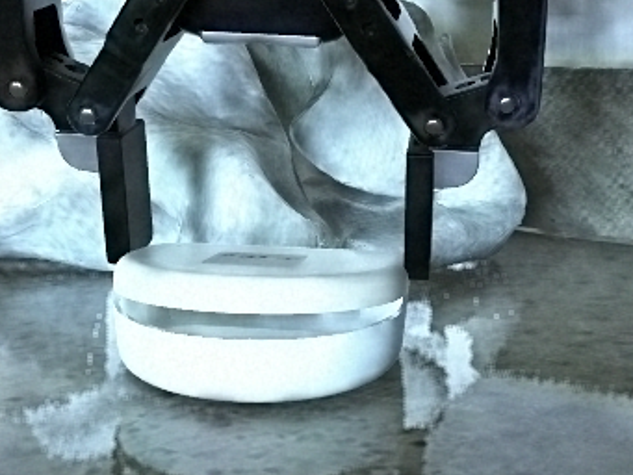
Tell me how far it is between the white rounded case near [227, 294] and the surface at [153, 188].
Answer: 10.4 cm
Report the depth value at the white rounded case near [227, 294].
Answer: 22.4 cm
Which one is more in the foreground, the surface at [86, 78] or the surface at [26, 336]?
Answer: the surface at [86, 78]
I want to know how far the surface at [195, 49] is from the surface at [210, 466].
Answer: 21.3 cm
